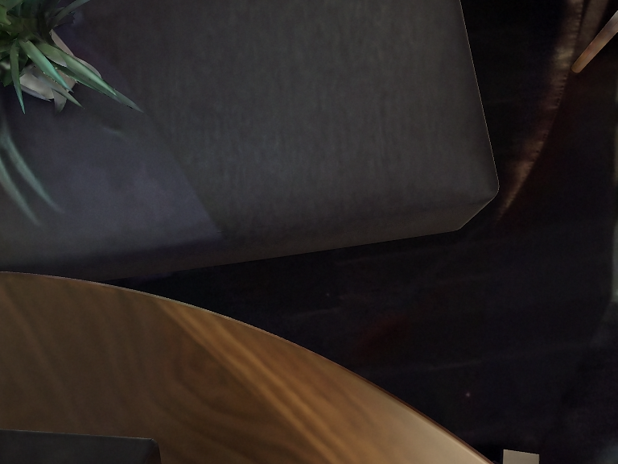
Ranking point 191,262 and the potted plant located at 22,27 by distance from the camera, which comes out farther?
Point 191,262
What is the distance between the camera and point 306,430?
About 22.9 cm
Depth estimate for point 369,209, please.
About 96.3 cm
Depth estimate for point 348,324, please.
About 126.5 cm
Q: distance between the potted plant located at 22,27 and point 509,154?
About 104.7 cm
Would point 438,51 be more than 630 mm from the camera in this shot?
Yes
